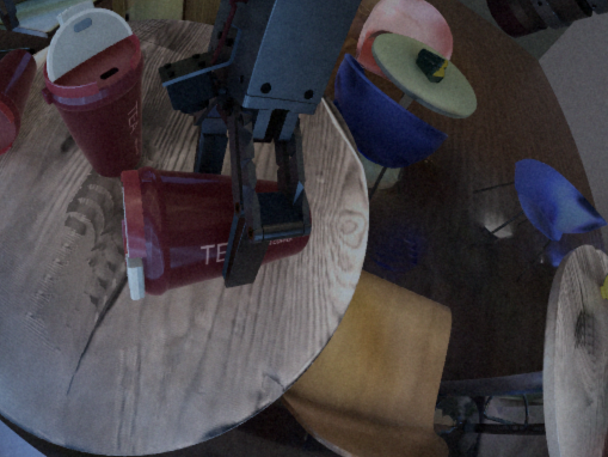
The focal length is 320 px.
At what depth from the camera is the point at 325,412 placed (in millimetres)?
501

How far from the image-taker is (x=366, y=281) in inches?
26.28

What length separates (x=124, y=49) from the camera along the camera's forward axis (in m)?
0.20

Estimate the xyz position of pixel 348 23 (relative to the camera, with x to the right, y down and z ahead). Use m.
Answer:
(0.019, -0.093, 0.121)

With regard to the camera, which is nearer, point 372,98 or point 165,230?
point 165,230

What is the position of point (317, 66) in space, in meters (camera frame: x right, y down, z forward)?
(0.005, -0.074, 0.132)

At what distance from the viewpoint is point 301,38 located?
0.12 m

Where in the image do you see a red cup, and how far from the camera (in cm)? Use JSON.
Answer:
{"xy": [189, 205], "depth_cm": 18.1}

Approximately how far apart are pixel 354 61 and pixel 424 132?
1.710ft

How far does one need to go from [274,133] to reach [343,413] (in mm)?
541

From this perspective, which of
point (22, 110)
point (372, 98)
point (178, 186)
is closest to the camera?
point (178, 186)

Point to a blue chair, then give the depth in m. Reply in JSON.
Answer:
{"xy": [547, 199], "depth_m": 1.310}

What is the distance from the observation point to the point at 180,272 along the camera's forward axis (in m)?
0.18

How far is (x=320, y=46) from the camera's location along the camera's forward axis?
12.5cm

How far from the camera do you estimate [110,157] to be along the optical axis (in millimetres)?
251

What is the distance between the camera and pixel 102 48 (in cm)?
18.3

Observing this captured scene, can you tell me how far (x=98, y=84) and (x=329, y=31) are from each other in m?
0.17

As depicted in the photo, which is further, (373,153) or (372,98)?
(373,153)

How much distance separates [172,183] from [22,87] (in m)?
0.30
